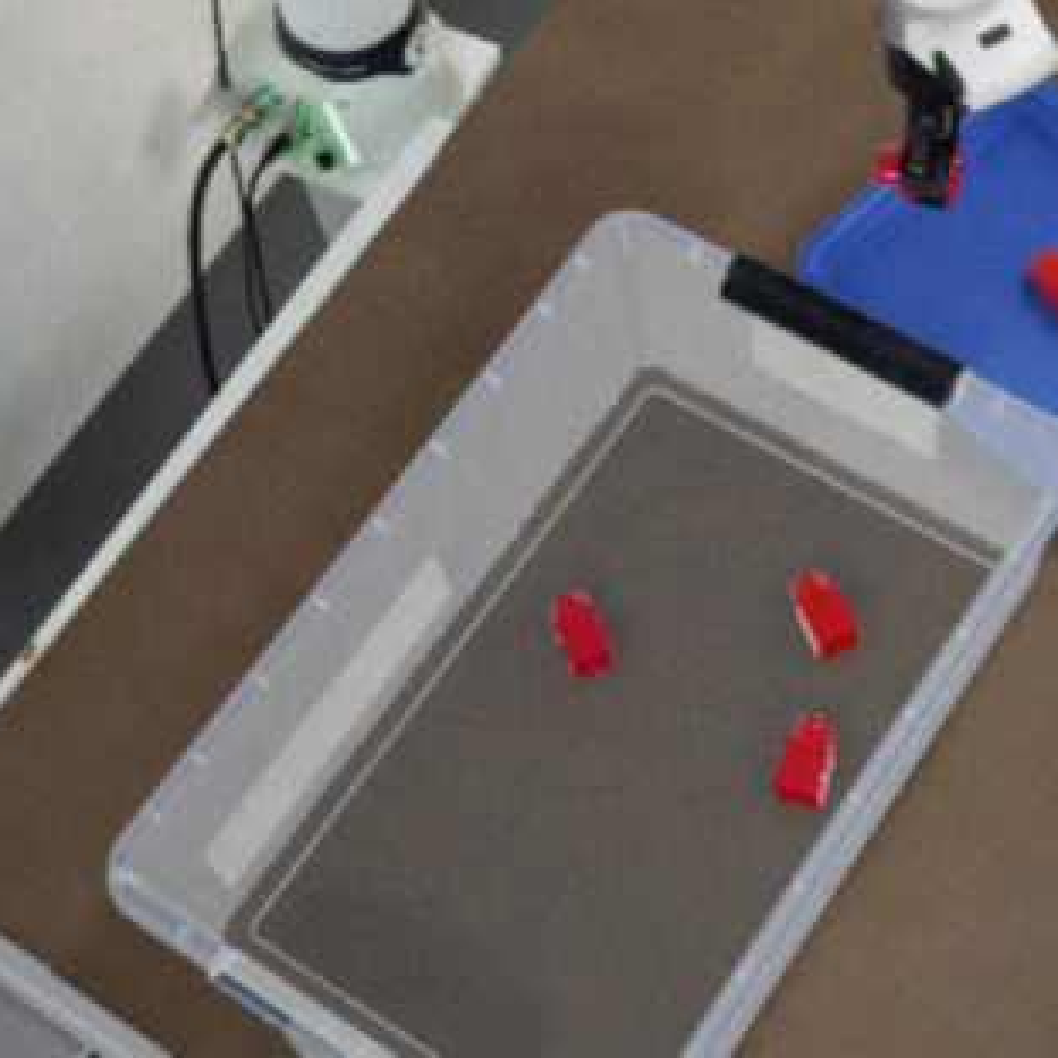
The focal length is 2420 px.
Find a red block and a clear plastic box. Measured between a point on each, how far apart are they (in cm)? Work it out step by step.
Red block: at (590, 641), depth ≈ 168.6 cm
Clear plastic box: at (515, 865), depth ≈ 164.6 cm
Gap across the image ≈ 15.7 cm
Depth gap = 168.6 - 164.6 = 4.0 cm
Distance = √(gap across the image² + depth gap²) = √(15.7² + 4.0²) = 16.2 cm
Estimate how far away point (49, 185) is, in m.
2.489
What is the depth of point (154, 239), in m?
2.703
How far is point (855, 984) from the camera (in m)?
1.593
